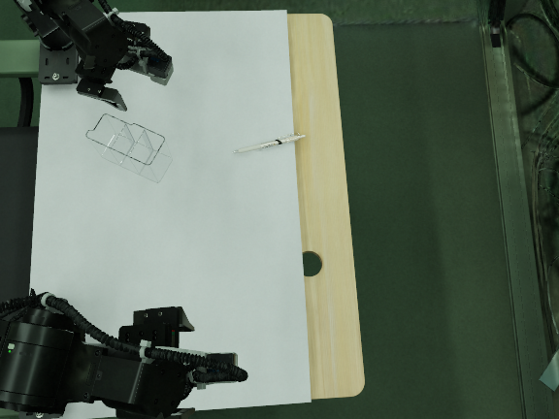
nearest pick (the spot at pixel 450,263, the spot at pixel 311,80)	the spot at pixel 311,80
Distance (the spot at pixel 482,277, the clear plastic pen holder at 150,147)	1.11 m
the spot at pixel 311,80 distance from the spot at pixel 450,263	0.83 m
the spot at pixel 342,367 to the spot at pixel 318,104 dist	0.53 m
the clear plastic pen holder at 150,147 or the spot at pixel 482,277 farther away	the spot at pixel 482,277
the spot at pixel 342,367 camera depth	1.08 m
